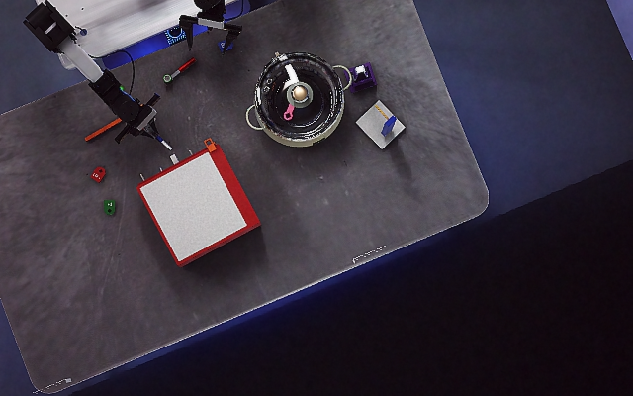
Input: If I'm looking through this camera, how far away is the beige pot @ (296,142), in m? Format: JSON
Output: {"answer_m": 4.49}
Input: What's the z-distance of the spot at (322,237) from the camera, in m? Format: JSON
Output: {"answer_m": 4.59}
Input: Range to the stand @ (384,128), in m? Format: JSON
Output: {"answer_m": 4.47}
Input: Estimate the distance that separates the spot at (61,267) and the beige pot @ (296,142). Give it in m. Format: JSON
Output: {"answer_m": 0.74}
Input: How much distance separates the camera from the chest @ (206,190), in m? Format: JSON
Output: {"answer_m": 4.46}
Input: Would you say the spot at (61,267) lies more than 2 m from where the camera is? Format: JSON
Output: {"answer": true}
